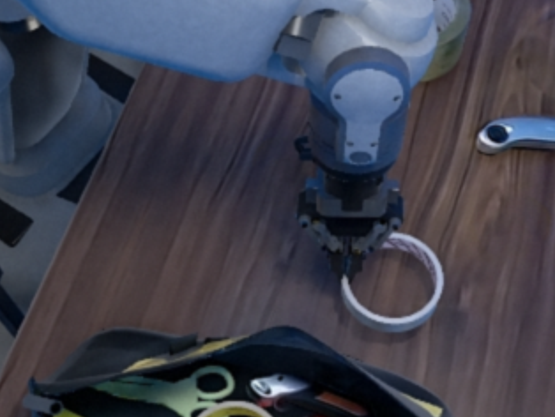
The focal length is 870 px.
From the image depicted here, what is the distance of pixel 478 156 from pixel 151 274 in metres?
0.380

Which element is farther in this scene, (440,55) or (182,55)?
(440,55)

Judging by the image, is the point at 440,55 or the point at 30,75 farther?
the point at 30,75

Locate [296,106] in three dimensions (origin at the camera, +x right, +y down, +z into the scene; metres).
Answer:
(0.021, -0.116, 1.000)

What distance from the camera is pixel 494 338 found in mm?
860

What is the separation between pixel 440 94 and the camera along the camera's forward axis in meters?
1.003

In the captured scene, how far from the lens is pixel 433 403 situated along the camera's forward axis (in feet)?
2.504

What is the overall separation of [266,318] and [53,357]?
0.217 metres

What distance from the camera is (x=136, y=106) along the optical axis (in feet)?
3.300

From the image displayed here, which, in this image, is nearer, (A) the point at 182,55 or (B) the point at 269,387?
(A) the point at 182,55

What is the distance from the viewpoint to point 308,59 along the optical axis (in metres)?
0.593

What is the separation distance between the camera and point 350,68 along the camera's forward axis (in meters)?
0.558

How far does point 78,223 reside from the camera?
93.4 cm

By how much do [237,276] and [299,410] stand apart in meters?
0.164

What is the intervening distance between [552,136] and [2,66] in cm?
66.2

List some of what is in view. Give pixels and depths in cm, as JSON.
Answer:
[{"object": "green scissors", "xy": [122, 387], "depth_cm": 83.5}, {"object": "white tape roll", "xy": [405, 326], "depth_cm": 81.4}]

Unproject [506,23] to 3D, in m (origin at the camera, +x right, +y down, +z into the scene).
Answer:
(0.273, -0.220, 1.050)

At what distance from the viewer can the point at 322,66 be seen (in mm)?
584
